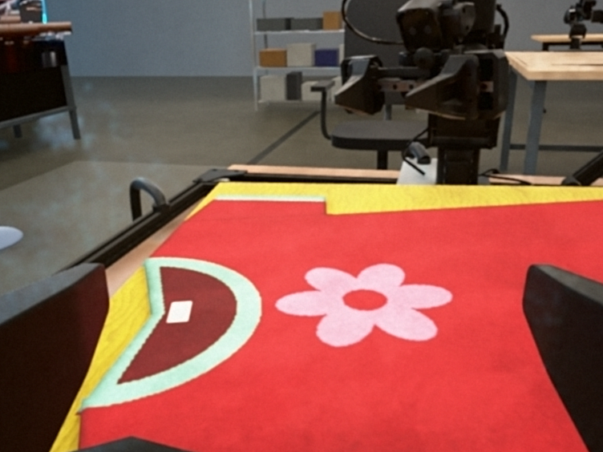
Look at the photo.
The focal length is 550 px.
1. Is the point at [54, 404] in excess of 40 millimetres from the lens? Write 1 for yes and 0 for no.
1
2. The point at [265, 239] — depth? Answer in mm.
Roughly 426 millimetres.
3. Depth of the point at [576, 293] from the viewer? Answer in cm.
Maybe 8.7 centimetres.
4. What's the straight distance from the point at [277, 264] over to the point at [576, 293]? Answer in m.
It's about 0.302 metres.
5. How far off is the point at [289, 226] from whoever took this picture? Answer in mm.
The camera is 451 millimetres from the point at [289, 226].
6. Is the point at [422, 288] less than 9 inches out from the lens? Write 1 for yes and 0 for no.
0
